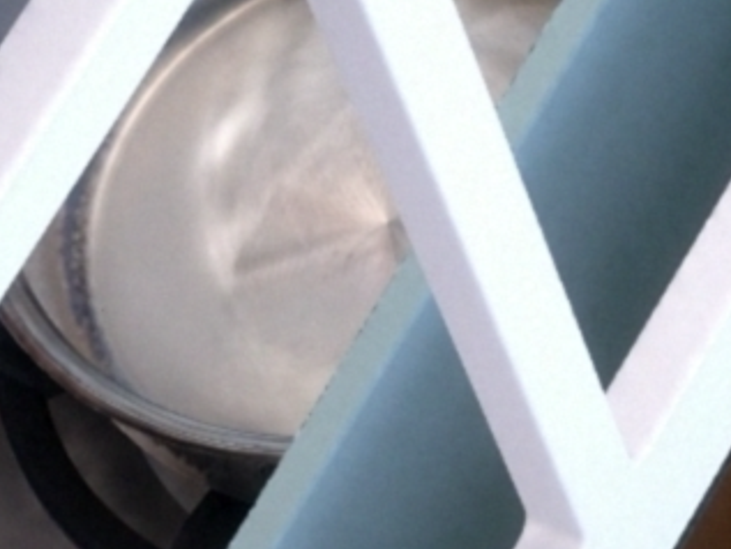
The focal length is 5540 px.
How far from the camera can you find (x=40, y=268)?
2.311ft

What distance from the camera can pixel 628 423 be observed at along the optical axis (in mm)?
459

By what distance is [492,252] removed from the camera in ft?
1.359

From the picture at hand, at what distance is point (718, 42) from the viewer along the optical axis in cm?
58.0

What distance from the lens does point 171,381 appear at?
0.704 meters

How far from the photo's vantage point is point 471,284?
416mm

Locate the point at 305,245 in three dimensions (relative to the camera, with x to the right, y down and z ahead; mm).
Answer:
(-8, -4, 711)

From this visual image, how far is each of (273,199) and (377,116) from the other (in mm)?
319

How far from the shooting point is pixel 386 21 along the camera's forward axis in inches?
15.10

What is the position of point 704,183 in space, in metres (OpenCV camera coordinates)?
(0.036, -0.010, 0.585)

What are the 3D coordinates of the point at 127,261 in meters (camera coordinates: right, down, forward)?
(-0.031, -0.002, 0.714)

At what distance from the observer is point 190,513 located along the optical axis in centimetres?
71.9

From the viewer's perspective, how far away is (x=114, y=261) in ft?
2.344
